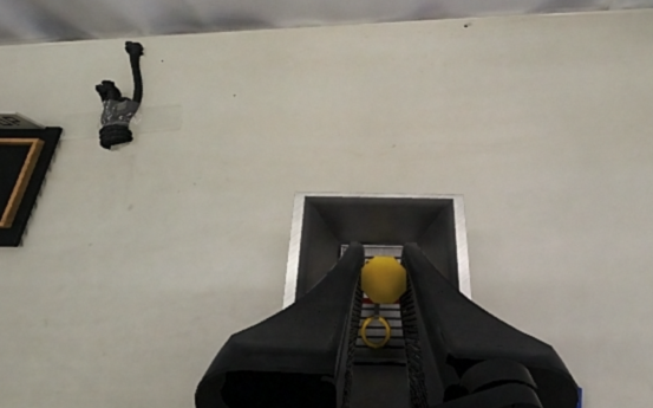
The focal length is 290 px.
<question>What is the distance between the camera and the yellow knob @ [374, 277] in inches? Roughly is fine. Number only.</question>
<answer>4</answer>
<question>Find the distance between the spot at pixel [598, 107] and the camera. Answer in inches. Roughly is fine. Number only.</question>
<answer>10</answer>
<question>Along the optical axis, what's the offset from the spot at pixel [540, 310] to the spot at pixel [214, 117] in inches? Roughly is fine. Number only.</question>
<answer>4</answer>
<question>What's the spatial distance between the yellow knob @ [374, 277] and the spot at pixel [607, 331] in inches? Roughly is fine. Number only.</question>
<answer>10</answer>
